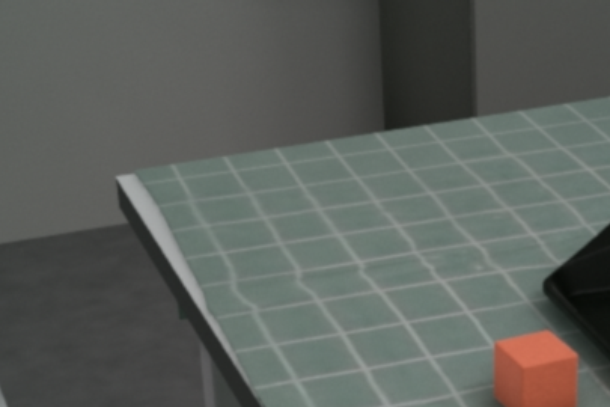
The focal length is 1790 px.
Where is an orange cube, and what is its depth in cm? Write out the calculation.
Pixel: (527, 391)
Edge pixels: (494, 376), (576, 376)
Size in the image = 576 − 494 = 82 px
True size ≈ 4.4 cm
Distance = focal length × true size ÷ size in the image = 1790 × 4.4 ÷ 82 = 96.0 cm
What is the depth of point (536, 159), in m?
1.272
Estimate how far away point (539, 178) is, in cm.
123.8
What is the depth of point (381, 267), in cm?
111.1
